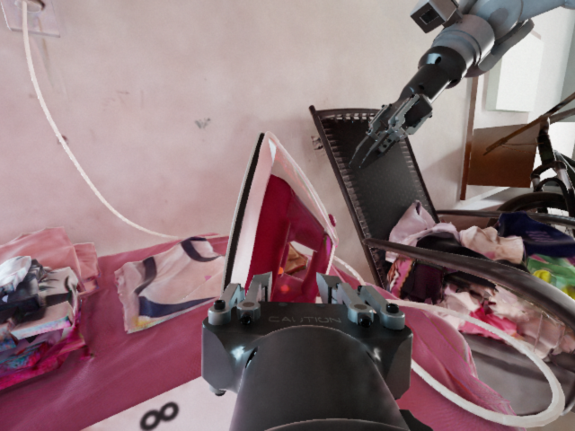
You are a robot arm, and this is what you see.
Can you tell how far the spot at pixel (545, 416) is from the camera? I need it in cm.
18.5cm.
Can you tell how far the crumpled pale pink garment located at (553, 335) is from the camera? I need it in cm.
47.9cm.
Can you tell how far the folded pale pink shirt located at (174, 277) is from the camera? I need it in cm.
42.1cm.
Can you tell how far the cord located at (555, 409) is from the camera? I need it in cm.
18.9cm.
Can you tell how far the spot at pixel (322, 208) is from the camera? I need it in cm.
26.1cm.
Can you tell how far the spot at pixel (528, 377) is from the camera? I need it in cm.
49.2cm.
